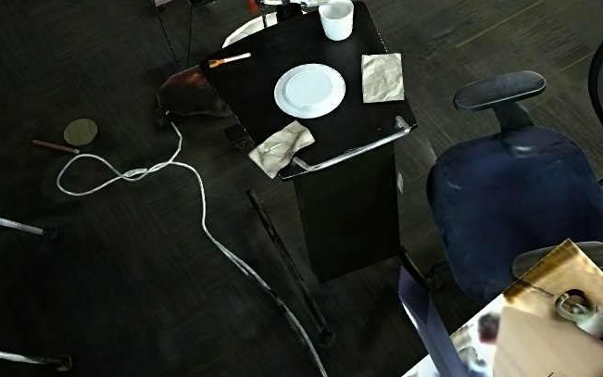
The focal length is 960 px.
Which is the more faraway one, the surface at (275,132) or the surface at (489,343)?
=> The surface at (275,132).
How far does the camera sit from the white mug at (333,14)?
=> 8.8 ft.
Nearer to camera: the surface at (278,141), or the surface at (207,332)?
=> The surface at (278,141).
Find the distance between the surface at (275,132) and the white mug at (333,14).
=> 1.4 ft.
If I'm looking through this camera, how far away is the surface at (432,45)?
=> 11.6 ft.
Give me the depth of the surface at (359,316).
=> 9.6 ft.
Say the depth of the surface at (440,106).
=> 11.1 ft.
